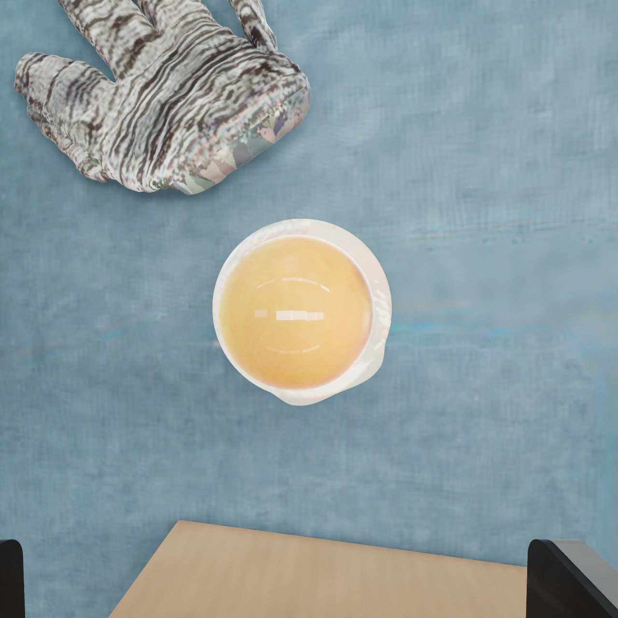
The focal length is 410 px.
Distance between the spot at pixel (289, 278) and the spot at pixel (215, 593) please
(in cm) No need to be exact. 14
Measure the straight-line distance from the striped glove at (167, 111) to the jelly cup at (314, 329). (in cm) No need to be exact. 12
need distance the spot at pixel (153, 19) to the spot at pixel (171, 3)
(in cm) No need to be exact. 1
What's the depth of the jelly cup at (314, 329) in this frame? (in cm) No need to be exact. 15
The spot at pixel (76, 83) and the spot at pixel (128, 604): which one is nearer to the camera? spot at pixel (128, 604)
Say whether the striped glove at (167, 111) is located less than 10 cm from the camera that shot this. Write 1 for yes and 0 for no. 0
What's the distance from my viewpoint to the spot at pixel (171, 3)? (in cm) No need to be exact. 20
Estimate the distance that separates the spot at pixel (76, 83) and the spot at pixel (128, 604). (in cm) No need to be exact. 23
